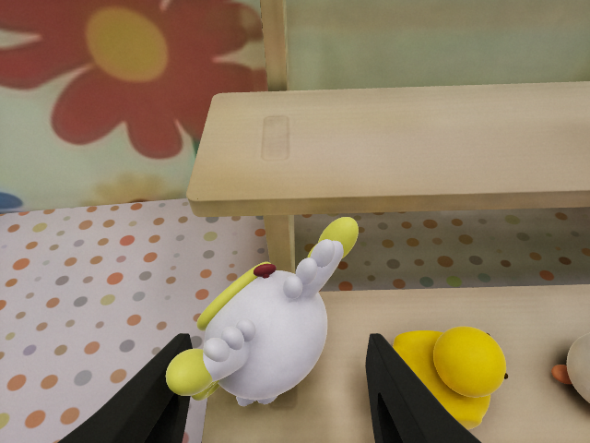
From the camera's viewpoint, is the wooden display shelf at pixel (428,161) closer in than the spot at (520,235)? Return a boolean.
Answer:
True
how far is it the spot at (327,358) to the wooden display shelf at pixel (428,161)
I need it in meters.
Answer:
0.08 meters.
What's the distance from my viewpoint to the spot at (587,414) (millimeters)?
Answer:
121 millimeters.
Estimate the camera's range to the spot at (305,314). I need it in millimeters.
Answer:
92 millimeters.
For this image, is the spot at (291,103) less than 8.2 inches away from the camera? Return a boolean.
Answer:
True
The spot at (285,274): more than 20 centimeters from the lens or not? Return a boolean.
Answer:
False
